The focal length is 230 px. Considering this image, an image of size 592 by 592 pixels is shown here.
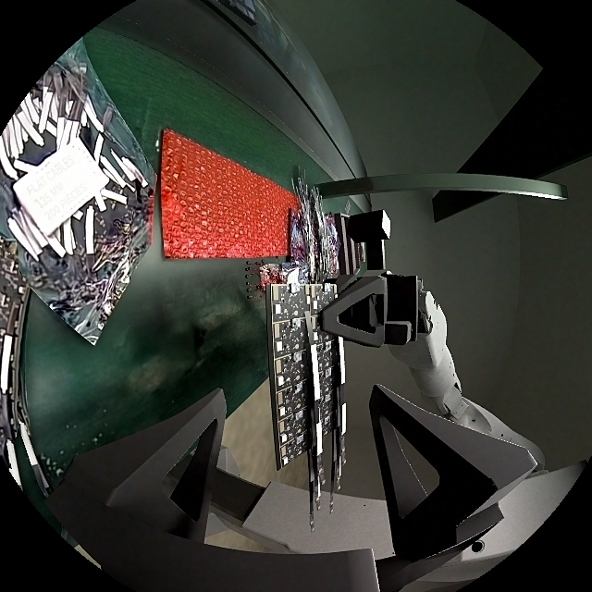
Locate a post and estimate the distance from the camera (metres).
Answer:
[413, 182], 0.505 metres

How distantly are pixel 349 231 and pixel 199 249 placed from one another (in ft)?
0.544

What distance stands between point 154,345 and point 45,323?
106 millimetres

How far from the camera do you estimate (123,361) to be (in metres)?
0.154

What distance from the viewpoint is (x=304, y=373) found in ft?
0.516

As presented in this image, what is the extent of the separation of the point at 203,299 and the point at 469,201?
5.765 feet

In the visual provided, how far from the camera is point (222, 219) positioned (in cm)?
27.0

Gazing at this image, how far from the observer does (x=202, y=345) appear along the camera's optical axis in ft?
0.806

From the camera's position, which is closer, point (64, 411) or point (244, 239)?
point (64, 411)

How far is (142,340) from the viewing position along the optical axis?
0.175m

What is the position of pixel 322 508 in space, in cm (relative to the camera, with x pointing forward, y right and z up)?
(37.4, 6.1, -49.1)

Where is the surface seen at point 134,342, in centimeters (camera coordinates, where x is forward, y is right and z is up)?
(16.7, -14.2, -4.1)

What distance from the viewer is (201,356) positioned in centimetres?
24.3

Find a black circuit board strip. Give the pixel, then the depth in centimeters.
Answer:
(289, 383), 14.6 centimeters

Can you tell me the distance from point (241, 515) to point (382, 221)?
66.5 centimetres

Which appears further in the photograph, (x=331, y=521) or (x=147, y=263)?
(x=331, y=521)

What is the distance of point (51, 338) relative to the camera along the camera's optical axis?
9.6 centimetres

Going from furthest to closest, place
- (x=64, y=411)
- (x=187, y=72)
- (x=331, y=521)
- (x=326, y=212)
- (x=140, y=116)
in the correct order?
(x=326, y=212) → (x=331, y=521) → (x=187, y=72) → (x=140, y=116) → (x=64, y=411)

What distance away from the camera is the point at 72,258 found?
0.347 ft

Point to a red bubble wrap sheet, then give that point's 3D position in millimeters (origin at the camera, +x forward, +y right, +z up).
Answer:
(196,223), at (230, -109, 80)
